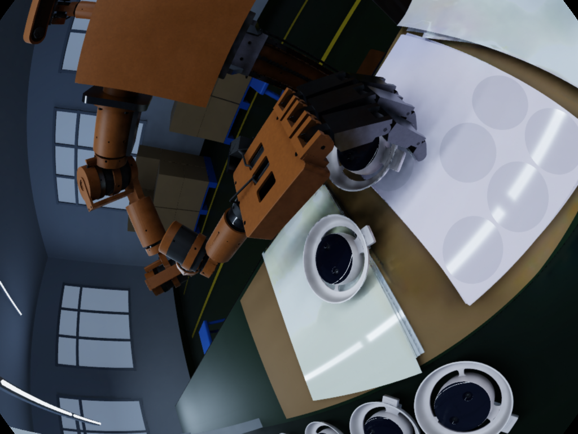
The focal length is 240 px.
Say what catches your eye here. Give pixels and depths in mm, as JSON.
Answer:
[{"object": "grey circle", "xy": [546, 129], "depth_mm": 151}, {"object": "label sheet", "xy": [436, 95], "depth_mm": 282}]

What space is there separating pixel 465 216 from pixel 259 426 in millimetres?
819

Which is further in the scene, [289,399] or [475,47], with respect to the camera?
[289,399]

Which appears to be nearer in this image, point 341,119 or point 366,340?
point 341,119

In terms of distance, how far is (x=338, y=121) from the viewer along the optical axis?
0.213 m

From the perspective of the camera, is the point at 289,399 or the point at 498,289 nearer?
the point at 498,289

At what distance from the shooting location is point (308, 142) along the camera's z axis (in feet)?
0.701

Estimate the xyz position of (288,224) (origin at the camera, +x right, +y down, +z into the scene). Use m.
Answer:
(-0.001, 0.016, 0.552)

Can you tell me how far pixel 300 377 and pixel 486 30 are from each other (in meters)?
0.749

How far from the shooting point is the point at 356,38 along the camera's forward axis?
4.377 ft

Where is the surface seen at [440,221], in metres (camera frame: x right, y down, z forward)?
(0.201, 0.006, 0.276)

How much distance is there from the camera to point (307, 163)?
22.5cm

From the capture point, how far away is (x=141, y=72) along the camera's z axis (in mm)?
339

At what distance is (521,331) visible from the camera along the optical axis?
172 mm

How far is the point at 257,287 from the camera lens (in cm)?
66.0

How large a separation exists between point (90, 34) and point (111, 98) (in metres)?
0.146

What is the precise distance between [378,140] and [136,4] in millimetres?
482

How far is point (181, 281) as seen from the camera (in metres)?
0.631
